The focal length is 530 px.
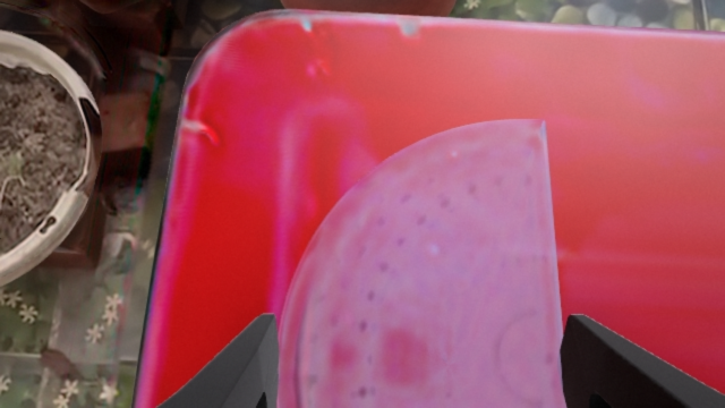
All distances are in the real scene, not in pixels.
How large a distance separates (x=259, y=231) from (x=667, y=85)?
0.12 meters

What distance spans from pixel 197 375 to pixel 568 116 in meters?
0.12

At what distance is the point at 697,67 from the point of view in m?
0.15

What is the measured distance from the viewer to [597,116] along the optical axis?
15.1cm

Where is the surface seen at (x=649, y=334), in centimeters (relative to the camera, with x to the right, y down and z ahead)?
(7.4, 3.4, 13.6)

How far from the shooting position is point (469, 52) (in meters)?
0.16

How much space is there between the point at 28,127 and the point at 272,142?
50.3 centimetres

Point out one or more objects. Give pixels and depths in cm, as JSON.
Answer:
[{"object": "cream pot", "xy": [17, 261], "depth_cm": 48.0}]

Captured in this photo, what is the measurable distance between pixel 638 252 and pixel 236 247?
108mm

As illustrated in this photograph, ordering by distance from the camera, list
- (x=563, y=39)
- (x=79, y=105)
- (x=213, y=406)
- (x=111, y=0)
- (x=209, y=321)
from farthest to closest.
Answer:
1. (x=111, y=0)
2. (x=79, y=105)
3. (x=563, y=39)
4. (x=209, y=321)
5. (x=213, y=406)

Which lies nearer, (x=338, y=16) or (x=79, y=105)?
(x=338, y=16)

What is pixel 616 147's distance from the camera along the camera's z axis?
5.87 inches

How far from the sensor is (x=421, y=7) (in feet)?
2.03

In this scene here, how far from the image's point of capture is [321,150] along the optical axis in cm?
14.9

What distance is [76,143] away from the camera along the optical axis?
529 mm

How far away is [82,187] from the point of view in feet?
1.65

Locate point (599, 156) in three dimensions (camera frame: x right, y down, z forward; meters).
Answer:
(0.067, -0.013, 0.148)

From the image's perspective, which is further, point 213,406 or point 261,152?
point 261,152
